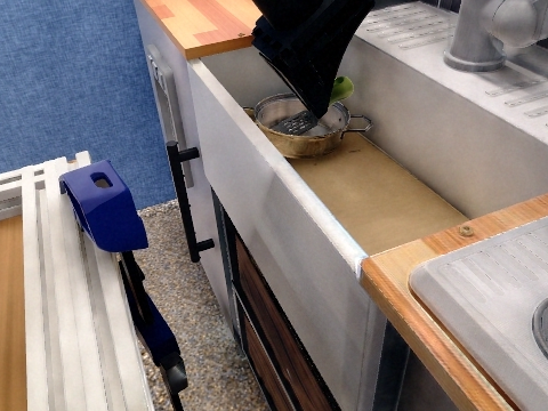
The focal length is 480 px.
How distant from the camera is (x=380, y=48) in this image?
1.461 ft

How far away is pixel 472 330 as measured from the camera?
0.635ft

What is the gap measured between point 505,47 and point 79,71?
69.9cm

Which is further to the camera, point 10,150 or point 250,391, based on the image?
point 10,150

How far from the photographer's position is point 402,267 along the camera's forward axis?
23.4cm

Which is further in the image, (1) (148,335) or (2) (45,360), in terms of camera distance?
(1) (148,335)

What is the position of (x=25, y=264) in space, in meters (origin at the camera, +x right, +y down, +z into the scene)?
(-0.116, 0.027, 0.220)

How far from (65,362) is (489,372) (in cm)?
16.0

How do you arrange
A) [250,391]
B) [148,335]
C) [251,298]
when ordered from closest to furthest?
[148,335] < [251,298] < [250,391]

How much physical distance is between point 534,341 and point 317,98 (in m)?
0.332

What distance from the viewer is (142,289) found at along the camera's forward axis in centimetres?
23.3

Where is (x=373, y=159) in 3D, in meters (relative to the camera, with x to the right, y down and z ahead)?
(0.099, -0.046, 0.479)

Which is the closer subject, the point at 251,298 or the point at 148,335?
the point at 148,335

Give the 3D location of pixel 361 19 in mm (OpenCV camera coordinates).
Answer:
(76, -162, 422)

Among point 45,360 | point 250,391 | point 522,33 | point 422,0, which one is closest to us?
point 45,360

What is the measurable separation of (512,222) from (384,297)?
0.088m

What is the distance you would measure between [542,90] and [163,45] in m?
0.434

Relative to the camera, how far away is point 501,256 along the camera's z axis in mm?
221

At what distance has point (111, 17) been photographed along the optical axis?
819 mm

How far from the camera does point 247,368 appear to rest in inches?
31.05

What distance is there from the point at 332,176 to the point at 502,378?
29.0 centimetres

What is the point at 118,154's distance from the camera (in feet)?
3.186

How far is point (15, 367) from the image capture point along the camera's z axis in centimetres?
20.0
